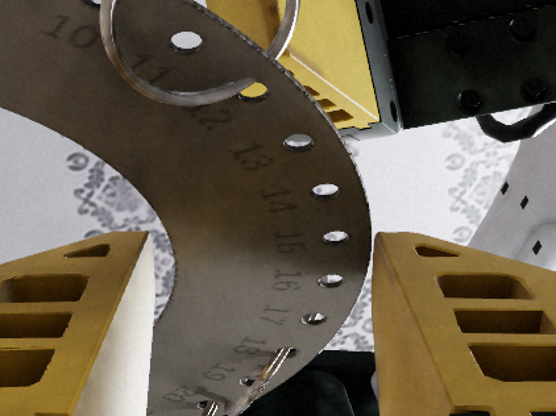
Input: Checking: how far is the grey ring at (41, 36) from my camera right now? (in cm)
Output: 13.0 centimetres
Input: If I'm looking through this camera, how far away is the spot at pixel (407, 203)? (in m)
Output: 0.894 metres
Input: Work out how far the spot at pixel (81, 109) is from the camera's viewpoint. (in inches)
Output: 5.5 inches
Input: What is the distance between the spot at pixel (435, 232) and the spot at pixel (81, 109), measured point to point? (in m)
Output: 0.780 metres
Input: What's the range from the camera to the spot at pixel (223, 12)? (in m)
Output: 0.257 metres
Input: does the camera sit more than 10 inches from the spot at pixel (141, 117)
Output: No
